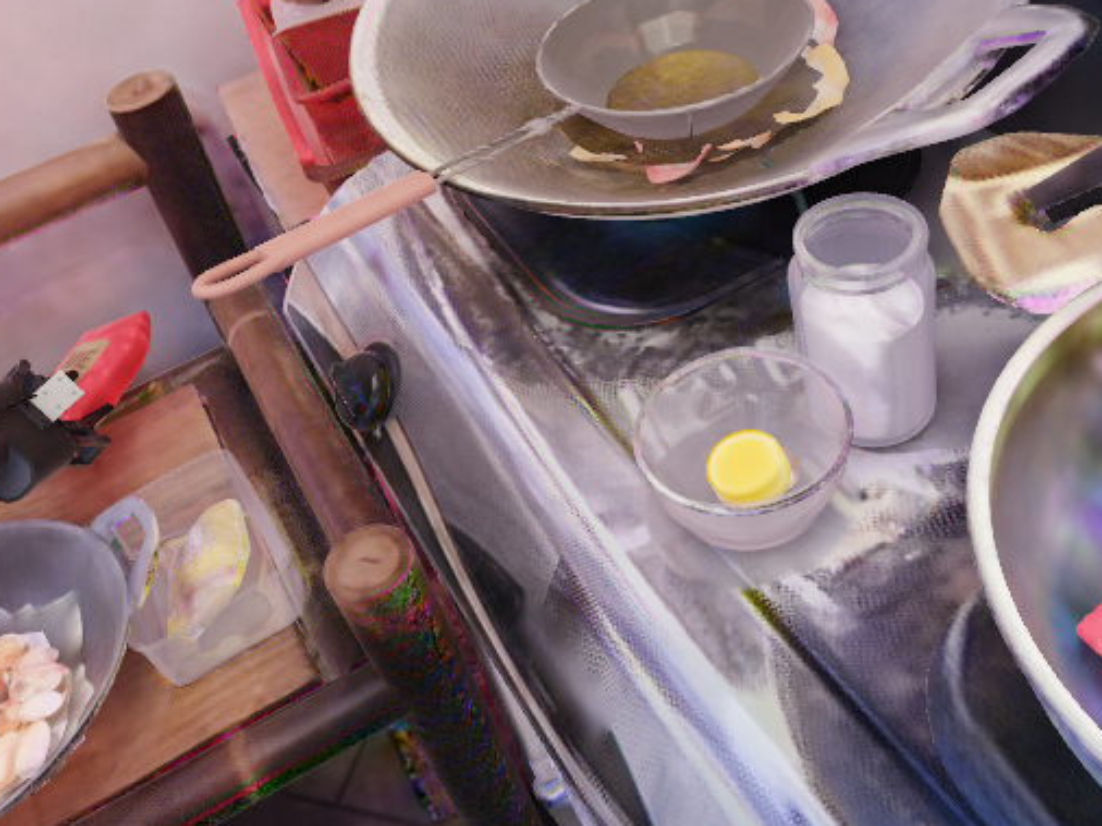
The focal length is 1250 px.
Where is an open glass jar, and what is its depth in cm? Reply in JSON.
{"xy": [891, 393], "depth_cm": 49.4}
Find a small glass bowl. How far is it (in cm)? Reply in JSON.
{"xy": [778, 408], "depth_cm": 52.5}
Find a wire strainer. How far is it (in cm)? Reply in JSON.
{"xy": [756, 29], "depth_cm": 66.7}
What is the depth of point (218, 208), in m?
1.163
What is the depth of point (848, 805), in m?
0.430
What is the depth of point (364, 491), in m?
0.986
